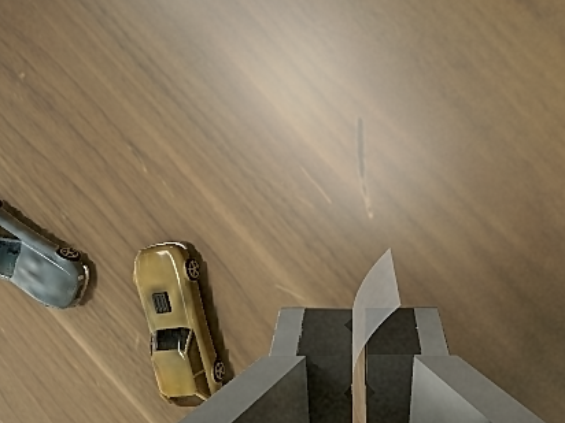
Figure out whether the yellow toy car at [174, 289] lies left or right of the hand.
Left, I think.
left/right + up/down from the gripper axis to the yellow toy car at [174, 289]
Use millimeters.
It's 76 mm to the left and 49 mm down in the gripper's frame.
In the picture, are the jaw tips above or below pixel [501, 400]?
In the picture, the jaw tips are above pixel [501, 400].
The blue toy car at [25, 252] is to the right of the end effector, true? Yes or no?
No
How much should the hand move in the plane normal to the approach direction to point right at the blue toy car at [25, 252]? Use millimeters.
To center the blue toy car at [25, 252] on the tool axis, the gripper moves 149 mm to the left and 42 mm down.
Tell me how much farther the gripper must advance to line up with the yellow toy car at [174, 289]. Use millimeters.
Around 92 mm to go.
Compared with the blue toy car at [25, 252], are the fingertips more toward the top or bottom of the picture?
The fingertips are nearer the bottom of the picture than the blue toy car at [25, 252].
